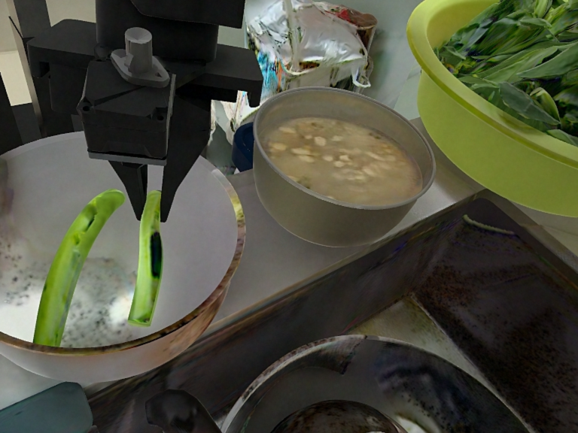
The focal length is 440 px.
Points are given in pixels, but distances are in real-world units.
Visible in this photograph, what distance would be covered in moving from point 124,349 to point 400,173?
0.246 meters

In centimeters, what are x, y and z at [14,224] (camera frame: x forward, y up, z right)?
(28.1, -0.5, -17.6)

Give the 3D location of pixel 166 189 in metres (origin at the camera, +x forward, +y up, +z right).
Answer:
(0.242, 0.015, -0.068)

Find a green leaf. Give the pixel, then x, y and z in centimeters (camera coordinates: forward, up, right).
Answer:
[515, 97], at (34.7, 9.5, 18.0)

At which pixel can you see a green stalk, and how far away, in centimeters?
(154, 268), 22.4 centimeters

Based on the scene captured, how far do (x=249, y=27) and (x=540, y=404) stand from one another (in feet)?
2.366

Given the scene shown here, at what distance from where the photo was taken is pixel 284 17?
78.0 cm

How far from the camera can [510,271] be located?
47.3cm

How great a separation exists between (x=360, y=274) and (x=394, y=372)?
0.116 metres

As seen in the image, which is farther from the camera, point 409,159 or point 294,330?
point 294,330

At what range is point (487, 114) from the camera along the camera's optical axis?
35.3 cm

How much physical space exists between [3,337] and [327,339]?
27.7 centimetres

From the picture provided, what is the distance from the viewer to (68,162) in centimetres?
29.1

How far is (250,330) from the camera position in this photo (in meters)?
0.352

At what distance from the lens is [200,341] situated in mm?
312

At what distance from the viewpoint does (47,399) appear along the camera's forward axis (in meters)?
0.236

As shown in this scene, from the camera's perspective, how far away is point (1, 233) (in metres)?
0.273

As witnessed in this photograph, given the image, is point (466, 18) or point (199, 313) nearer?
point (199, 313)

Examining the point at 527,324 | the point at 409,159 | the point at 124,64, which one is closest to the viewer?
the point at 124,64
